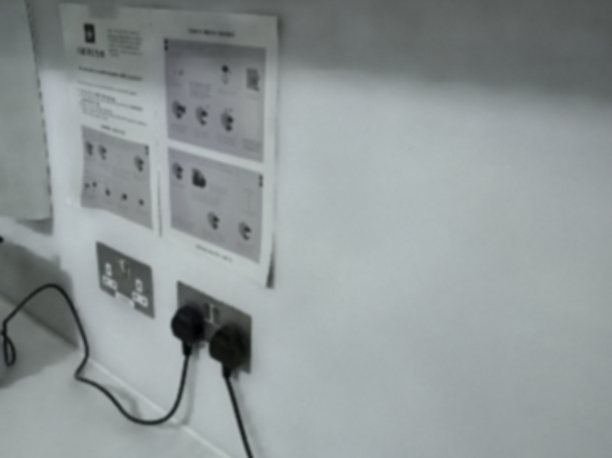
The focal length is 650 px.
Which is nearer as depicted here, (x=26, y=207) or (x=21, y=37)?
(x=21, y=37)

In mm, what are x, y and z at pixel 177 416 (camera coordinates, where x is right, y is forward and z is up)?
(-198, 970, -290)

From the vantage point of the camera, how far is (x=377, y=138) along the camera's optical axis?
0.615 meters

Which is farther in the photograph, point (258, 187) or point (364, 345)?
point (258, 187)

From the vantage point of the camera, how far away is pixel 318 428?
0.764 m

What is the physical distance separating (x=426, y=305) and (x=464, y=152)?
15.0 cm

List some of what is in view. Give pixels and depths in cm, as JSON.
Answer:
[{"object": "instruction sheet", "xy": [206, 149], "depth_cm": 77.5}, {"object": "double wall socket", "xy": [122, 269], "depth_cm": 96.8}]

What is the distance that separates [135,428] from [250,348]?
0.284 m

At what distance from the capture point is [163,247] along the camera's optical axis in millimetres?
885

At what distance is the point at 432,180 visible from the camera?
58.8 centimetres

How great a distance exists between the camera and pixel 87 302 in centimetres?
107.6

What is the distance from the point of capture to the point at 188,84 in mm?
767

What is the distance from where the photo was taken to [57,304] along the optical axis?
3.795ft

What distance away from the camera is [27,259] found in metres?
1.197

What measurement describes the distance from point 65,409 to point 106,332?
5.63 inches

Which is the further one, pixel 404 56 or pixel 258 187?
pixel 258 187

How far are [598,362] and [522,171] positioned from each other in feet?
0.530

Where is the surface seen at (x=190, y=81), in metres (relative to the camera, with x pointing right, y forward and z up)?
(-0.137, 0.764, 0.174)
